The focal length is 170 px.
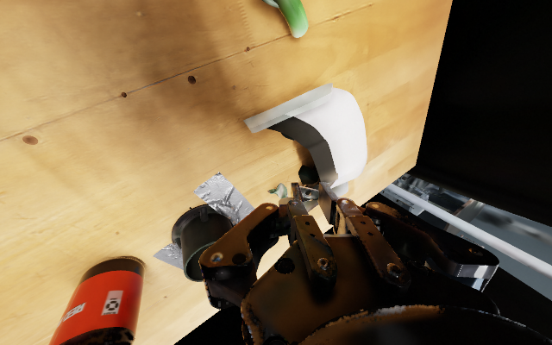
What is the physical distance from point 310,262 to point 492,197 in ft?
2.576

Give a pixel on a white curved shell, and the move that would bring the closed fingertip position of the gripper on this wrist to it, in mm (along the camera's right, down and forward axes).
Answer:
(310, 124), offset (17, -84, 67)

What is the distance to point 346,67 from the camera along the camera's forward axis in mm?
291

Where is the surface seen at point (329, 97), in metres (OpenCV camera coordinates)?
(0.068, -0.096, 0.221)

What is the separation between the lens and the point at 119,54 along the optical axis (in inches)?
6.55

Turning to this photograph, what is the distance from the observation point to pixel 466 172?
528 mm

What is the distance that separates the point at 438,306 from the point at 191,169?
259 millimetres

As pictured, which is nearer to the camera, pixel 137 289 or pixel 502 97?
pixel 137 289

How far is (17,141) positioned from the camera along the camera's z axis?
0.160 m

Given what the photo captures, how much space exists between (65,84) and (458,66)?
699 millimetres

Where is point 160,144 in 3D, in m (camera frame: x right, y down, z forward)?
(-0.142, -0.035, 0.213)

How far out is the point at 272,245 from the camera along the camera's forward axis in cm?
11.6

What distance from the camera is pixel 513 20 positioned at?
320mm

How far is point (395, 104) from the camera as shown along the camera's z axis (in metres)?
0.392

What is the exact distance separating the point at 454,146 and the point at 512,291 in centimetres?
38.5

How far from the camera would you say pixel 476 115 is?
16.86 inches

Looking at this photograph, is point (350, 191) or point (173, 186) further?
point (350, 191)

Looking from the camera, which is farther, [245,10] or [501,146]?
[501,146]
